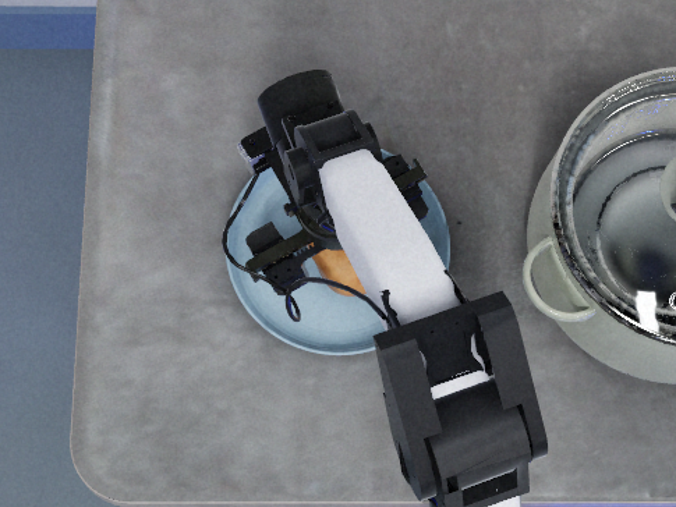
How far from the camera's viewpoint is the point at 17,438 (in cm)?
212.5

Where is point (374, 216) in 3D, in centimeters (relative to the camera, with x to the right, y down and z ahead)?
(2.4, -2.4, 105.8)

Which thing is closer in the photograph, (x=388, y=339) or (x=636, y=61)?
(x=388, y=339)

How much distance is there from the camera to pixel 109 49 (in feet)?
4.843

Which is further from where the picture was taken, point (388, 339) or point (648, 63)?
point (648, 63)

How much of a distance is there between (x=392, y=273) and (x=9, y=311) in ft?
4.130

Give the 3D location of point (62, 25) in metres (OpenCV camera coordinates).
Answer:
(-0.386, -0.318, 2.218)

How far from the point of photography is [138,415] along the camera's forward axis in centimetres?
137.6

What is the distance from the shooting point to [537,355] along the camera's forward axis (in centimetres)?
140.0

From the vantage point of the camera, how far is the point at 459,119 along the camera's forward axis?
1.463 m

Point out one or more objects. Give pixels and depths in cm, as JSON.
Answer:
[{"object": "grey green cooking pot", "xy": [584, 321], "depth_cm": 131.8}]

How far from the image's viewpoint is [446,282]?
1.009 metres

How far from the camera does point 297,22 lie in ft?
4.883

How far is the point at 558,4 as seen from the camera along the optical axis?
150.0 cm

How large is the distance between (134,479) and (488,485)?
0.433 meters

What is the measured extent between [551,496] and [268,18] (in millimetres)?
507

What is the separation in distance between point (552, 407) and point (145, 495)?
35.7cm
